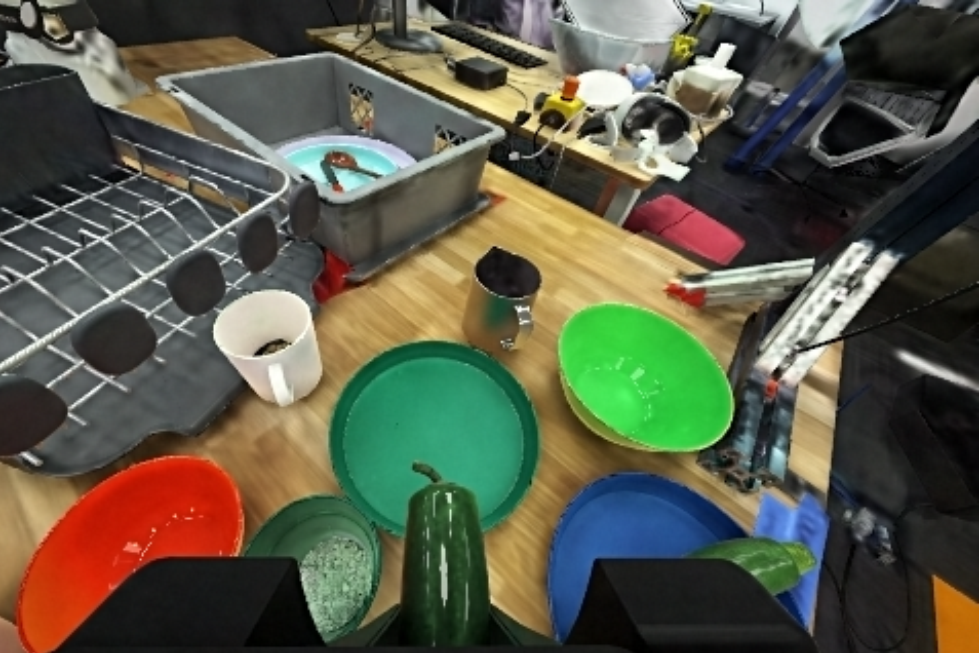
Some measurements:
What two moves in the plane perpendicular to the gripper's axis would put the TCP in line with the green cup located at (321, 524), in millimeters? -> left: 84mm, down: 49mm
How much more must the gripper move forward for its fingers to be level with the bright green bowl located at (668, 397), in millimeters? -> roughly 231mm
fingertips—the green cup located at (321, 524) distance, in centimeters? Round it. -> roughly 14cm
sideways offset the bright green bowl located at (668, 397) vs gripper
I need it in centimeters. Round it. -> right: 23cm
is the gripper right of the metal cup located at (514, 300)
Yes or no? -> no
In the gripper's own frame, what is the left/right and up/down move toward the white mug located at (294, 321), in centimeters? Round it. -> left: 14cm, up: 7cm
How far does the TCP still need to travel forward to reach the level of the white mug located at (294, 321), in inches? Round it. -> roughly 9in
